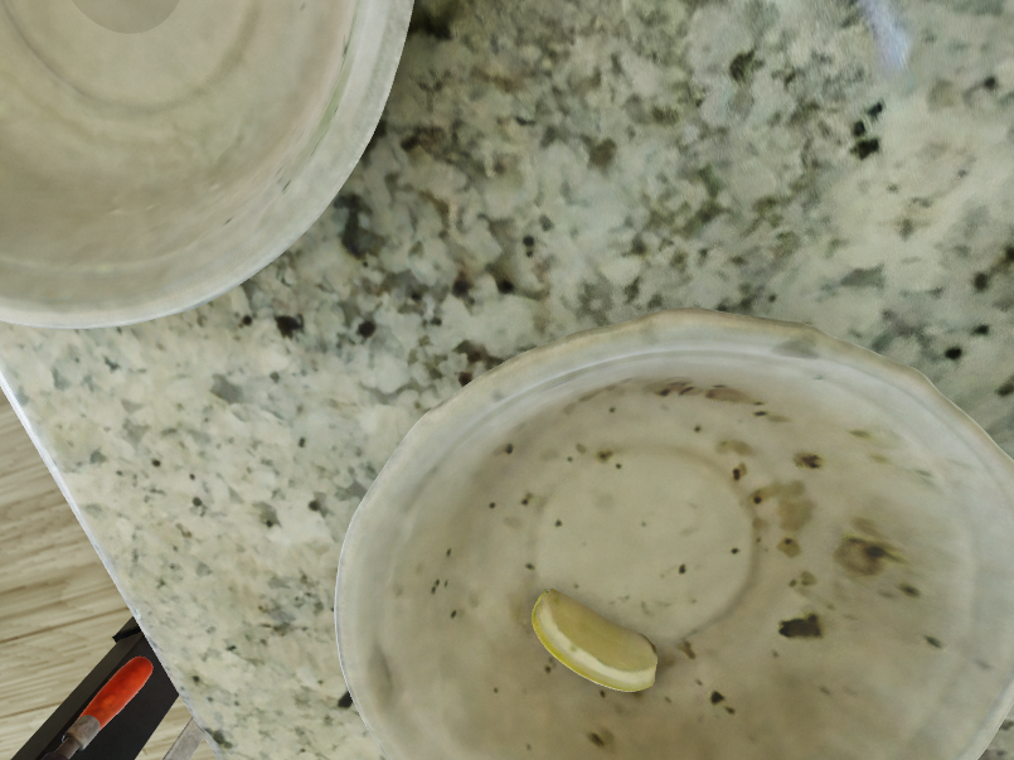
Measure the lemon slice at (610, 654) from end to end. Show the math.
Physical size ≈ 5.4 cm
Endpoints: (531, 613), (654, 677)
Size in the image = √((654 - 531)² + (677 - 613)²) = 139 px
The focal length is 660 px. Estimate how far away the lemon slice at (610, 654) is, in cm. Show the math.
Depth = focal length · physical size / size in the image = 660 · 5.4 / 139 = 25.6 cm
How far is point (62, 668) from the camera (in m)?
1.506
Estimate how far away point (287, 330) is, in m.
0.241
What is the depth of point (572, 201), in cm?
21.7
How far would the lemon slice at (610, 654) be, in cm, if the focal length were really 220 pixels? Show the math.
Depth = focal length · physical size / size in the image = 220 · 5.4 / 139 = 8.5 cm
